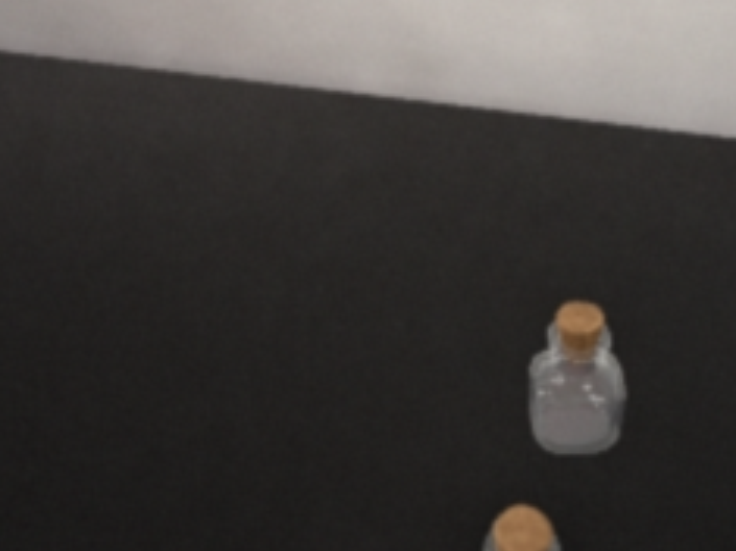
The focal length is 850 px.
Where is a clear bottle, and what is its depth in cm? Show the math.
Pixel: (565, 411)
Edge pixels: (530, 388), (623, 388)
Size in pixels = 623 - 530 = 93 px
Actual size: about 1.6 cm
Depth = focal length * actual size / size in pixels = 850 * 1.6 / 93 = 14.6 cm
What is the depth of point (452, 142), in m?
0.25
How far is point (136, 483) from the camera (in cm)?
15.1
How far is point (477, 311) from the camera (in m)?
0.19
